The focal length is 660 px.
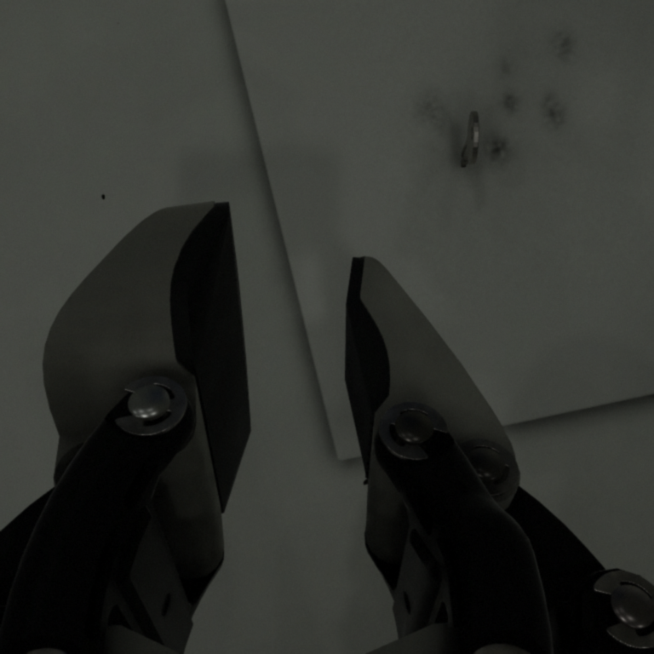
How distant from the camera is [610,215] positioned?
0.257 metres

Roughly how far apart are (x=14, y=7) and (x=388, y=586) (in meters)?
0.308

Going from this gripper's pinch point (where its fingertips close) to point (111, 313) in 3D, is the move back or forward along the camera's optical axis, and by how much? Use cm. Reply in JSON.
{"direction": "back", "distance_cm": 4.7}

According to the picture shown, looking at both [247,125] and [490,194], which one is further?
[247,125]

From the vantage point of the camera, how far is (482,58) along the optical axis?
0.859 ft

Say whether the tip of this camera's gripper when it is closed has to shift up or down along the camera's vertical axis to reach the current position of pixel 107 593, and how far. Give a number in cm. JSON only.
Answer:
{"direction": "down", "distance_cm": 3.9}

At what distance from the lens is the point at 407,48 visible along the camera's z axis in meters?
0.266

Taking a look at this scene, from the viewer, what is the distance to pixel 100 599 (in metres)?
0.068

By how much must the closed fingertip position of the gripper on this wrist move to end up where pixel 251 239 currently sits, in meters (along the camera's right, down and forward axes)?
(-0.027, -0.027, 0.154)

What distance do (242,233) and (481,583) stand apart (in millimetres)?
237

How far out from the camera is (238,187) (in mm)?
286

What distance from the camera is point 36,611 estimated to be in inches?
2.49

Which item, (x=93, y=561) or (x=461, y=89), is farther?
(x=461, y=89)

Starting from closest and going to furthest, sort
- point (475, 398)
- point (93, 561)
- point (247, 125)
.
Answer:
point (93, 561)
point (475, 398)
point (247, 125)

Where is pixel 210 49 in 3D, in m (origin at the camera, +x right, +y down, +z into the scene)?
(-0.051, -0.121, 0.286)

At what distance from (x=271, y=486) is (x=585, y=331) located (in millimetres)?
147

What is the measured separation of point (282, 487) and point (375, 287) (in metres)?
0.193

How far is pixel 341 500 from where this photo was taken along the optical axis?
285mm

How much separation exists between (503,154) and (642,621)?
0.215m

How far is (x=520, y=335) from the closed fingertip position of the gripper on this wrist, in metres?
0.156

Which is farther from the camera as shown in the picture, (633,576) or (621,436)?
(621,436)

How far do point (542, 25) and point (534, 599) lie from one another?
25.0 centimetres

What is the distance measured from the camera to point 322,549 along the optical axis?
28.7cm

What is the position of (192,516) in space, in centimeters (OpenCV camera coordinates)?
(-1.9, 2.7, 9.5)

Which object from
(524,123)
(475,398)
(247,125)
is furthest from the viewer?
(247,125)

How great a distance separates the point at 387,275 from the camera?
0.117 meters

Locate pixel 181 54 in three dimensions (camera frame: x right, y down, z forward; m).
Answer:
(-0.064, -0.119, 0.288)
